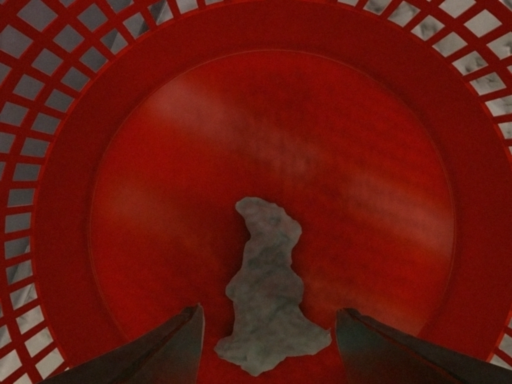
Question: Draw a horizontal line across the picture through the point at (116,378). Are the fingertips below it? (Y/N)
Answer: N

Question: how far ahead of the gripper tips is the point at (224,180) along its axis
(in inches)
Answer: 1.8in

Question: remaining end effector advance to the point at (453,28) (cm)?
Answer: 3.1cm

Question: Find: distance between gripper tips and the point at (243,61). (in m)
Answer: 0.099m

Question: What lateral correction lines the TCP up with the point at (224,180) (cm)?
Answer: left: 2.1cm

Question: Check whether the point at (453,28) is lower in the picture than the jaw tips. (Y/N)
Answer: N

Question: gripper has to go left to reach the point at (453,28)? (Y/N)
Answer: N

